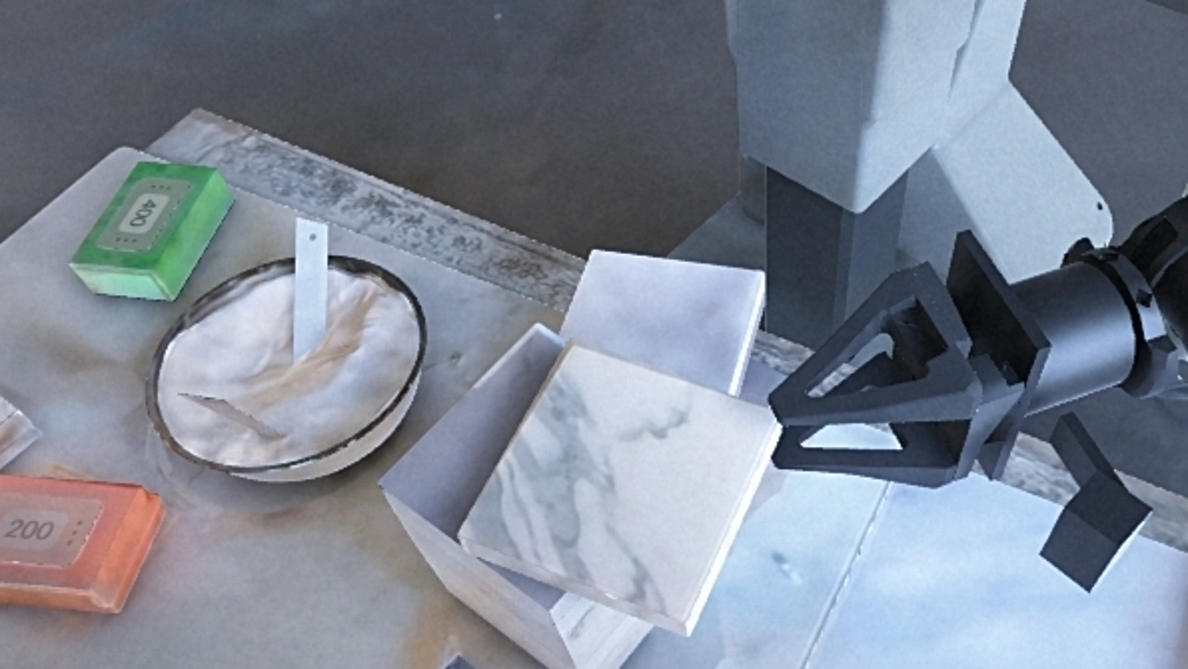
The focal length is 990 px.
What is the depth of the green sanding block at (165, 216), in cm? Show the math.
Physical size ≈ 10.2 cm
Opposite edges: (113, 295), (199, 166)
Size in the image = √((199 - 113)² + (295 - 166)²) = 155 px
Depth = focal length · physical size / size in the image = 990 · 10.2 / 155 = 65.1 cm
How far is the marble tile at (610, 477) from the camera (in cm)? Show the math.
Physical size ≈ 10.3 cm
Opposite edges: (511, 439), (738, 526)
Size in the image = √((738 - 511)² + (526 - 439)²) = 243 px
Depth = focal length · physical size / size in the image = 990 · 10.3 / 243 = 42.0 cm
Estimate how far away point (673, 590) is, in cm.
37.5
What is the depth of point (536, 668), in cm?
49.2
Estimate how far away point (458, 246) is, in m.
0.673
